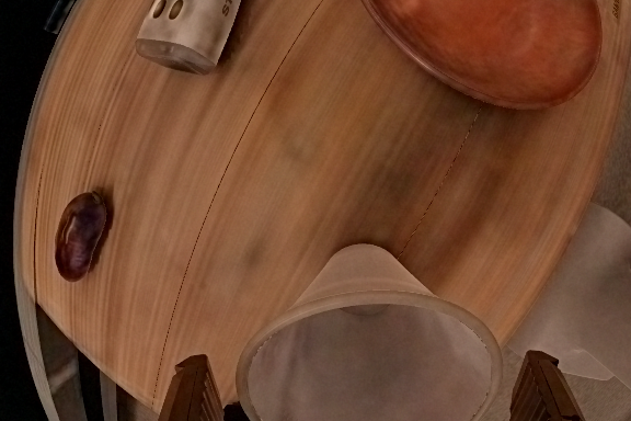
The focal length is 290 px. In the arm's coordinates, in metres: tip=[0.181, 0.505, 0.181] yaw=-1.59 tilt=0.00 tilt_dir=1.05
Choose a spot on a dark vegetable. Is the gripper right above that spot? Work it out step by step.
Dark vegetable: at (81, 209)
Spot straight below the gripper: (362, 279)
Gap right in the image ~ -0.249 m
Gap up in the image ~ 0.055 m
Image right, in the arm's axes = (cos(yaw), sin(yaw)) = (cos(-1.59), sin(-1.59)) = (-0.019, -1.000)
Image up, in the arm's axes = (-sin(yaw), cos(yaw)) = (1.000, -0.019)
Move = gap right * image right + gap up * image up = -0.249 * (-0.019, -1.000) + 0.055 * (1.000, -0.019) = (0.060, 0.248) m
Goal = tip + move = (0.181, 0.505) + (0.060, 0.248) = (0.241, 0.753) m
Length of the move = sqrt(0.060**2 + 0.248**2) = 0.255 m
Lined up (within 0.02 m)? 0.255 >= 0.02, so no
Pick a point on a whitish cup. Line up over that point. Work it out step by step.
Whitish cup: at (348, 360)
Spot straight below the gripper: (362, 279)
Gap right in the image ~ -0.010 m
Gap up in the image ~ -0.036 m
Image right, in the arm's axes = (cos(yaw), sin(yaw)) = (cos(-1.59), sin(-1.59)) = (-0.019, -1.000)
Image up, in the arm's axes = (-sin(yaw), cos(yaw)) = (1.000, -0.019)
Move = gap right * image right + gap up * image up = -0.010 * (-0.019, -1.000) + (-0.036) * (1.000, -0.019) = (-0.036, 0.011) m
Goal = tip + move = (0.181, 0.505) + (-0.036, 0.011) = (0.145, 0.516) m
Length of the move = sqrt((-0.036)**2 + 0.011**2) = 0.038 m
Lined up before moving (within 0.02 m)? 0.038 >= 0.02, so no
